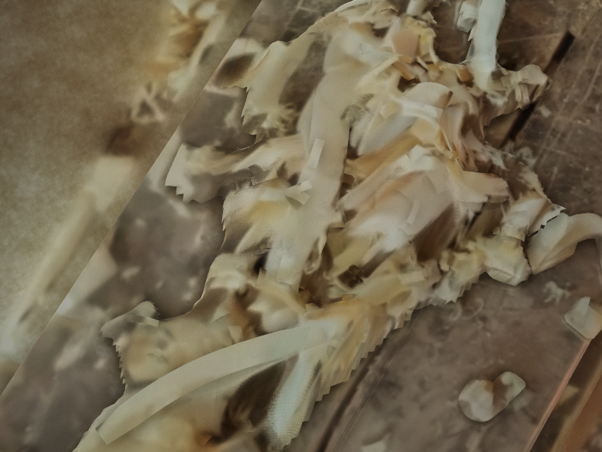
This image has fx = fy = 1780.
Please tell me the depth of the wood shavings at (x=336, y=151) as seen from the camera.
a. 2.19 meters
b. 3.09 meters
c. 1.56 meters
c
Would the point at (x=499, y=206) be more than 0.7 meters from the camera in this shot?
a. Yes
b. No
a
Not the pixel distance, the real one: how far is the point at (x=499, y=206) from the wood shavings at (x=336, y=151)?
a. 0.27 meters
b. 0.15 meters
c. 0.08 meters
b
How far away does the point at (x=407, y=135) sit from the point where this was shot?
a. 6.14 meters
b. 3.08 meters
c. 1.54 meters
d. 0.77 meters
c
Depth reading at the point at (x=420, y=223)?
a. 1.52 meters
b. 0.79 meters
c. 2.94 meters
a
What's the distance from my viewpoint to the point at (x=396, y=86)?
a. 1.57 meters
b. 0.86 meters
a
